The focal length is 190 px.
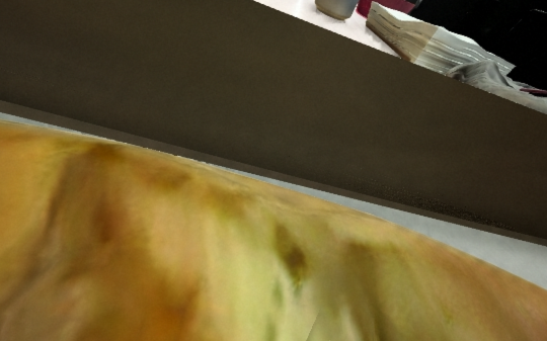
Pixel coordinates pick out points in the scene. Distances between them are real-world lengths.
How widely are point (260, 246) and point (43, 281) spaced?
0.033 metres

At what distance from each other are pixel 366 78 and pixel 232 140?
0.042 m

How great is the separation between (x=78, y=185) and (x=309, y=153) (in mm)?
57

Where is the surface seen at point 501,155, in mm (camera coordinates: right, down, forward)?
(75, -5, 65)

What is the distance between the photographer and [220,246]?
37 mm

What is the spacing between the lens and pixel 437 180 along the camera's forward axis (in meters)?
0.072

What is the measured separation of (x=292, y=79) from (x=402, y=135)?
0.127 ft

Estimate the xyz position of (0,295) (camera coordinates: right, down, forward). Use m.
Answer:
(-0.038, 0.018, 0.026)

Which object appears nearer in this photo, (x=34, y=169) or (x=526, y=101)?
(x=34, y=169)

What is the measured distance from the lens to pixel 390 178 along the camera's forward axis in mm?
72

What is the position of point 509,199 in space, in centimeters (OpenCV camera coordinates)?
(9.4, 1.2, 7.8)

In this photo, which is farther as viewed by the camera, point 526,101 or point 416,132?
point 526,101

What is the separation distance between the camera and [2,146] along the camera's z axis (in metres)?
0.033

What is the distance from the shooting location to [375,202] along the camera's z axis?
0.252ft

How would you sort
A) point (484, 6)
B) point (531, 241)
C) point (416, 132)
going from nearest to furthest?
point (416, 132) < point (531, 241) < point (484, 6)

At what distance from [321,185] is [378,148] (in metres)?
0.023

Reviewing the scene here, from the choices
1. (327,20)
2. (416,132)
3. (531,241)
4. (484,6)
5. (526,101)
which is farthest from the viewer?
(484,6)

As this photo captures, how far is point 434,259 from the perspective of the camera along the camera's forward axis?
0.047 m

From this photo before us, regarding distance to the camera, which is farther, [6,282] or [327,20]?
[327,20]

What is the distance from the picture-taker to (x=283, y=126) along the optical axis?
0.061 metres

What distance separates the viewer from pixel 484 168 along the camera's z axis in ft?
0.224

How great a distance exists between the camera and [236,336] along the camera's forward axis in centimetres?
3.1

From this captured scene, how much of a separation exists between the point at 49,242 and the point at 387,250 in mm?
64
